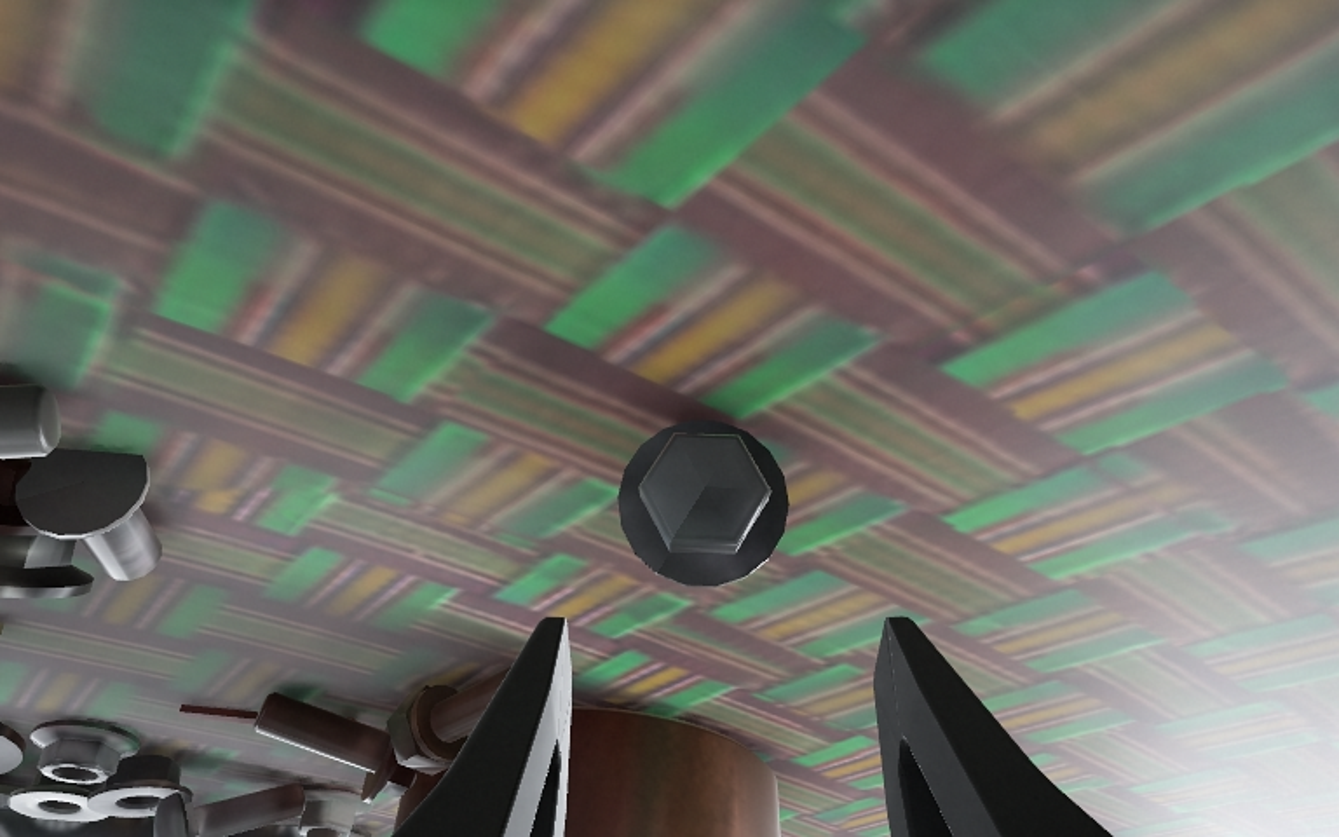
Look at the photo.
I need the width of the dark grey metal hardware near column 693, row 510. Somewhere near 0.025 m.
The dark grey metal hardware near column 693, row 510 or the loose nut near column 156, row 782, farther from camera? The loose nut is farther.
